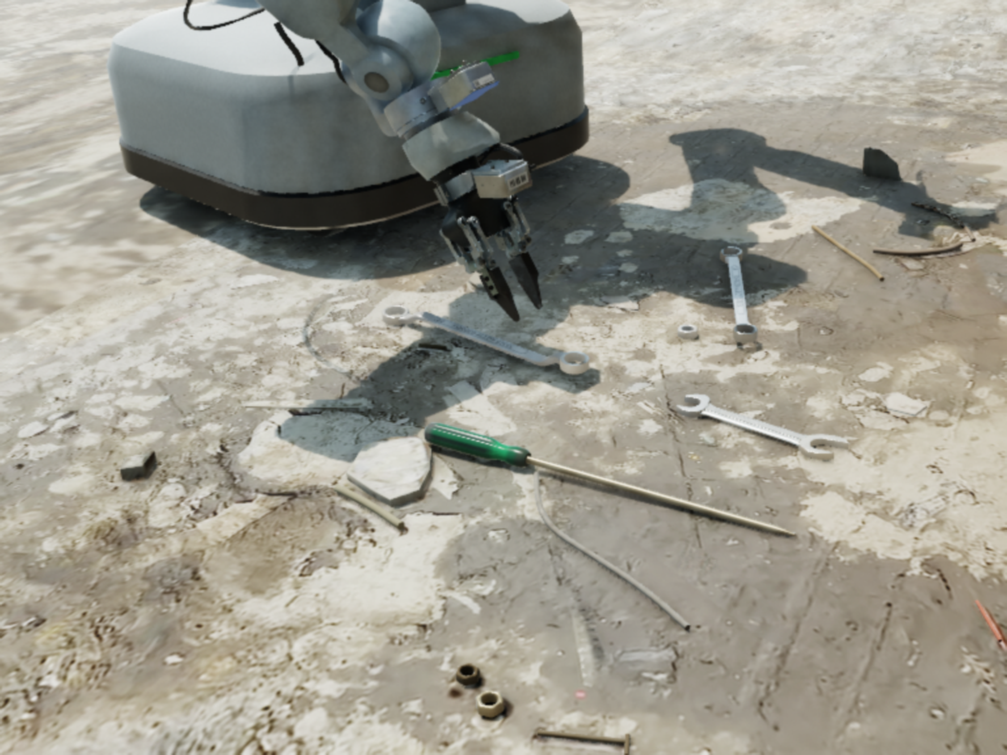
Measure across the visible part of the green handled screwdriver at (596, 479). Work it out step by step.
True span ≈ 35.2 cm
Opposite edges: (424, 430), (793, 536)
Span in the image = sqrt((793 - 424)^2 + (536 - 430)^2) = 384 px
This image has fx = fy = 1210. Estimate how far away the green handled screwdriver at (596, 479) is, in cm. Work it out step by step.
Distance from the camera = focal length * true span / span in the image = 1210 * 35.2 / 384 = 110.9 cm
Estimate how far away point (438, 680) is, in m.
0.855
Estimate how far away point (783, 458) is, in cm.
108.9
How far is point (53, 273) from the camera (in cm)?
163.1
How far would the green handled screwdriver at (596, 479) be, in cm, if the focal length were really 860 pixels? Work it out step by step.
Distance from the camera = focal length * true span / span in the image = 860 * 35.2 / 384 = 78.8 cm
